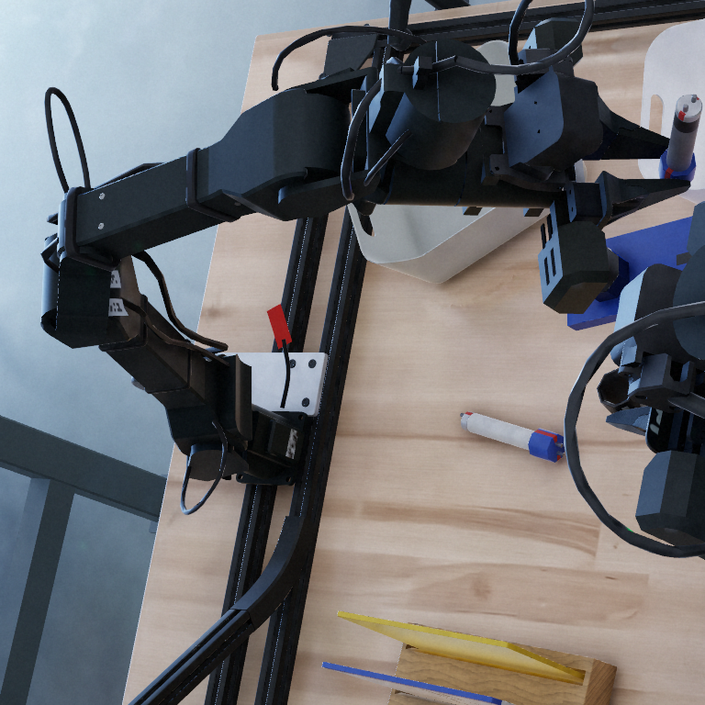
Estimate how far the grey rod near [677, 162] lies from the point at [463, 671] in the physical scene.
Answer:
Best guess: 1.5 feet.
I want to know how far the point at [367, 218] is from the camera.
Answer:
Roughly 6.1 feet.
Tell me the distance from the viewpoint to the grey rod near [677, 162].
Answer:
Its depth is about 4.4 feet.
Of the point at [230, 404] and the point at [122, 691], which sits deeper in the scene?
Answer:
My answer is the point at [122, 691].
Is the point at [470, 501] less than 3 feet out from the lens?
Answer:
no
